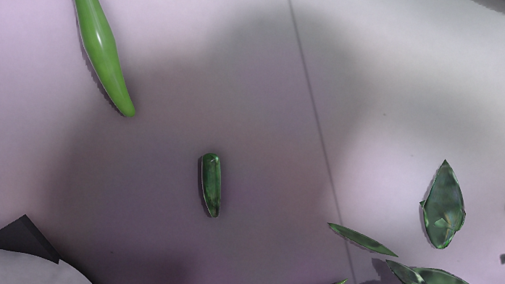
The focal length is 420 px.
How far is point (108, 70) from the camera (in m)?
0.286
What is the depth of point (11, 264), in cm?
35.2
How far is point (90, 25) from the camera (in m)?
0.276
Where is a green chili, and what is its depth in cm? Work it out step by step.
Location: (93, 40)
Endpoints: (83, 45), (114, 37)
Apparent size = √((114 - 83)² + (45 - 37)²) = 32 px
Real size ≈ 2.1 cm
Distance = focal length · real size / apparent size = 420 · 2.1 / 32 = 27.6 cm
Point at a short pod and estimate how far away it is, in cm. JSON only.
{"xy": [213, 185], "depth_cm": 31.5}
